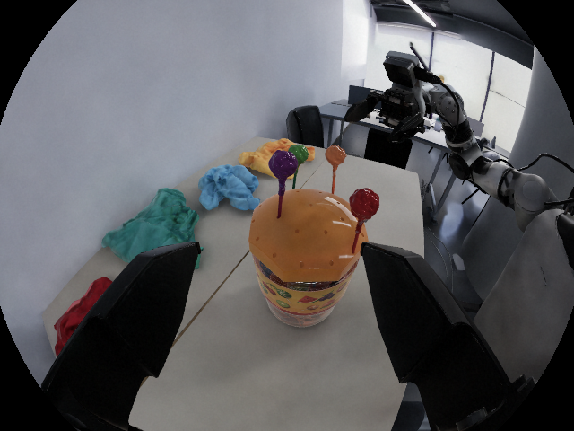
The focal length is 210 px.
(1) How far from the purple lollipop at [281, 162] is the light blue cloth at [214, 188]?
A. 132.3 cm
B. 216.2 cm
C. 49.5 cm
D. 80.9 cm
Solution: C
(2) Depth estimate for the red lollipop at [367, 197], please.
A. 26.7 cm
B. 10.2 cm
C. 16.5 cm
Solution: C
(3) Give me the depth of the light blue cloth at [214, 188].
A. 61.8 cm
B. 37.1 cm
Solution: A
